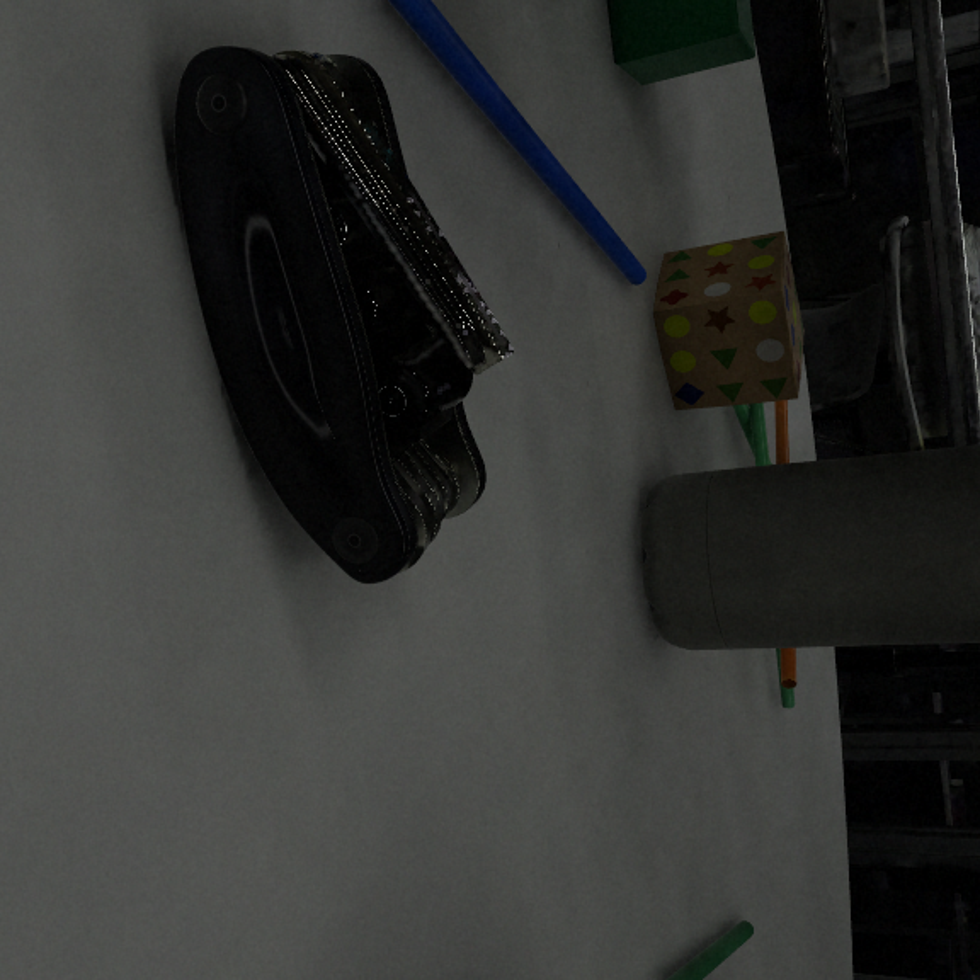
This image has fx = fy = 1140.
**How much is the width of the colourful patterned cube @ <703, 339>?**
Approximately 6.4 centimetres

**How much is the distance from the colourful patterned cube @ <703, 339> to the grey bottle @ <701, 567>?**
Approximately 11.9 centimetres

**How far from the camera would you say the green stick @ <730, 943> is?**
Approximately 48.5 centimetres

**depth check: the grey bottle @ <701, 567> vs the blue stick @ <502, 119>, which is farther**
The grey bottle

